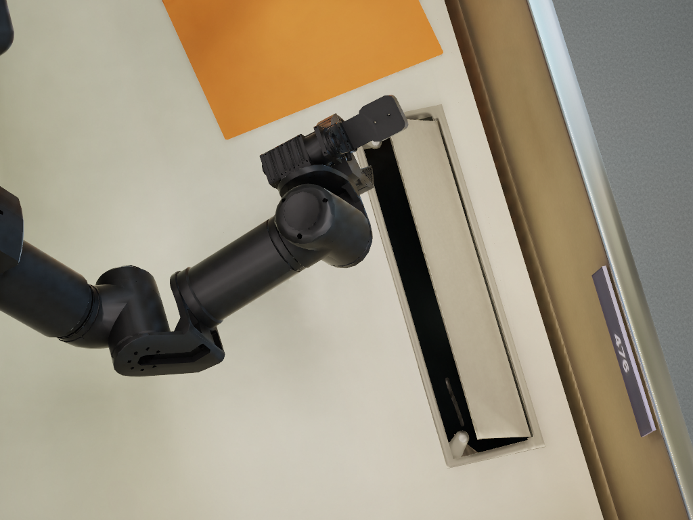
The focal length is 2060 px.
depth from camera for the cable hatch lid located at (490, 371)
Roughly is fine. 2.8 m
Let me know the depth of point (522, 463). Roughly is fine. 2.8 m
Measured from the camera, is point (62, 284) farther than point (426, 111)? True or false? false
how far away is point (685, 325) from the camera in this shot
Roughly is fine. 3.7 m
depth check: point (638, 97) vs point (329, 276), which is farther point (638, 97)
